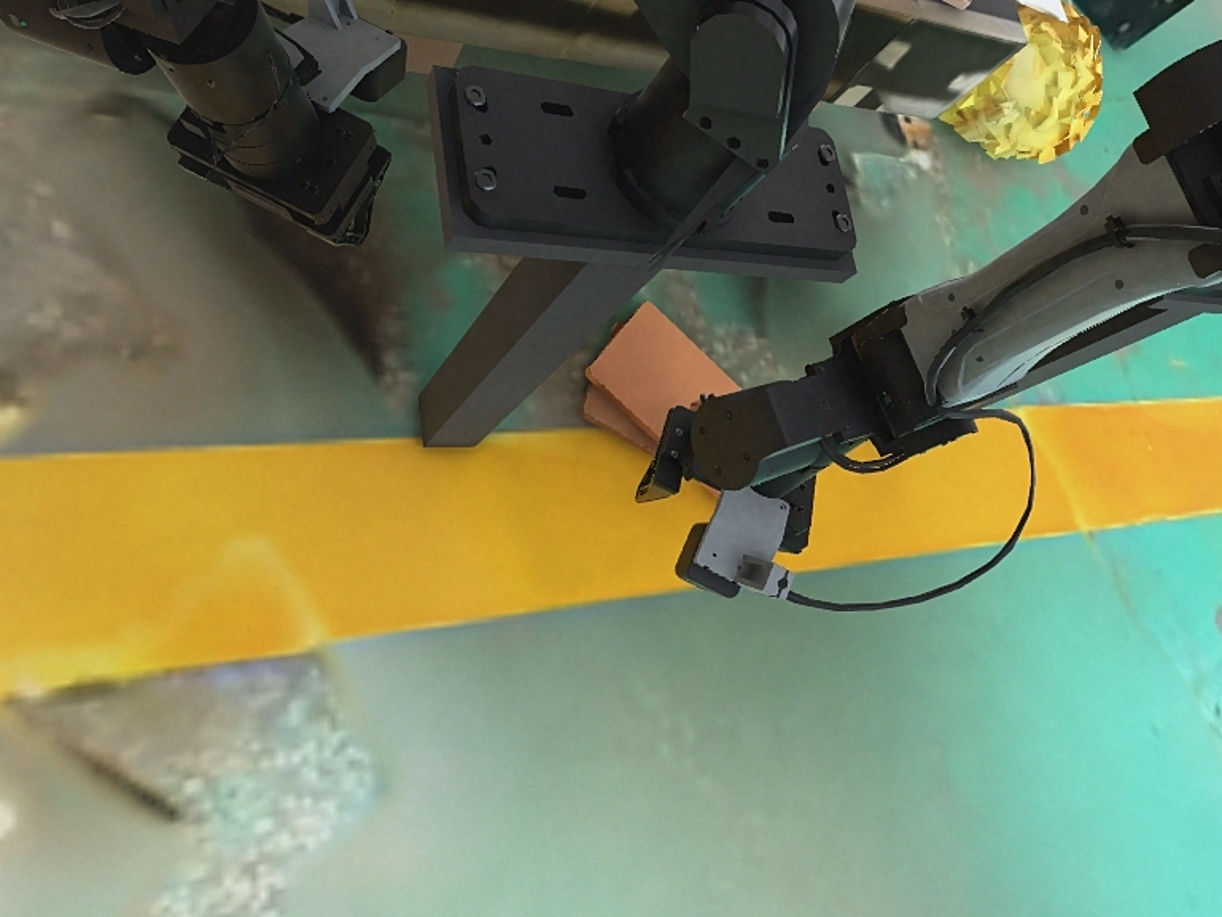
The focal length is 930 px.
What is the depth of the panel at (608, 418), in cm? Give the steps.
Real size ≈ 7.2 cm
Endpoints: (584, 396), (643, 452)
Size in pixels = √((643 - 584)² + (452 - 396)²) = 81 px
Depth = focal length · real size / size in pixels = 930 · 7.2 / 81 = 82.7 cm
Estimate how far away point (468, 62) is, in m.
0.85
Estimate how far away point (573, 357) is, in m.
0.81
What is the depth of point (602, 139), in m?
0.41
